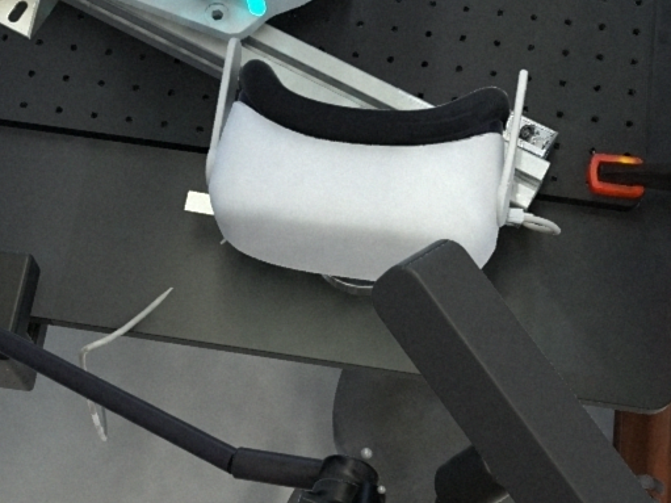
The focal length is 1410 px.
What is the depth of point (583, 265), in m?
0.992
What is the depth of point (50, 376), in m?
0.880
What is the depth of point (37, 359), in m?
0.886
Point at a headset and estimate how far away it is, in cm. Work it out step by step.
Pixel: (361, 185)
Endpoints: (210, 149), (513, 182)
Span in pixels = √((513 - 210)² + (182 - 149)²) = 305 px
Actual span ≈ 18.8 cm
Distance from the camera = focal length × actual span / span in pixels = 1410 × 18.8 / 305 = 86.9 cm
